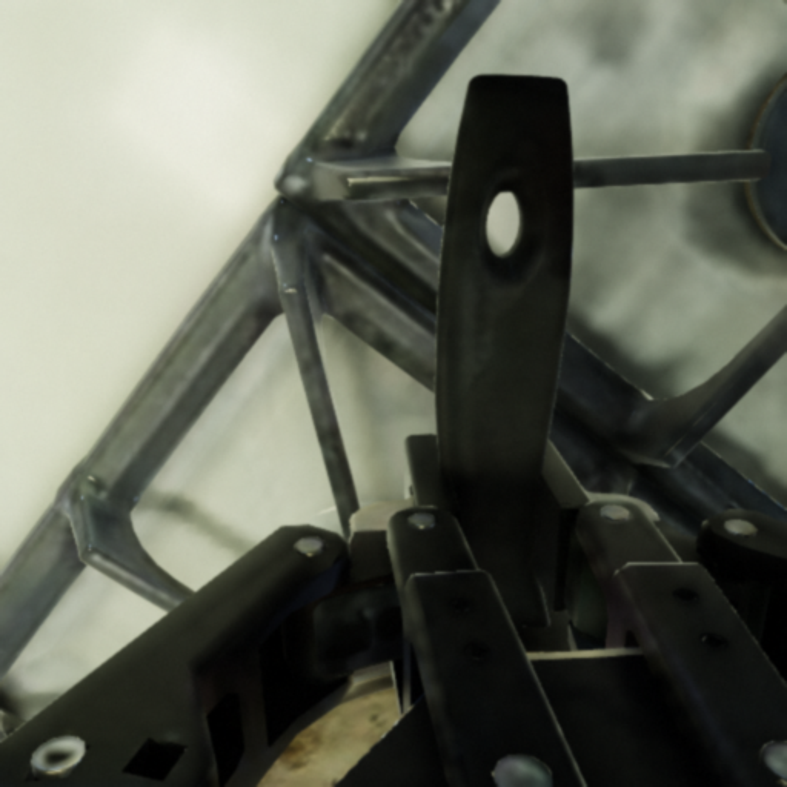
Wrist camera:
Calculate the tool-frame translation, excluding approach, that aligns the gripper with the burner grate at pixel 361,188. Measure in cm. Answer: Left by 2.3 centimetres / up by 5.9 centimetres.
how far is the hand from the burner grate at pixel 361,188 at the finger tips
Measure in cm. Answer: 7.4 centimetres.
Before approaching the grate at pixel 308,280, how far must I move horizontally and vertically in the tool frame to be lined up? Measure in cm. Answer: Left by 3.7 centimetres / up by 3.4 centimetres.
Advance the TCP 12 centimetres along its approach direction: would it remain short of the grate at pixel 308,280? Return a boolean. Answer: False
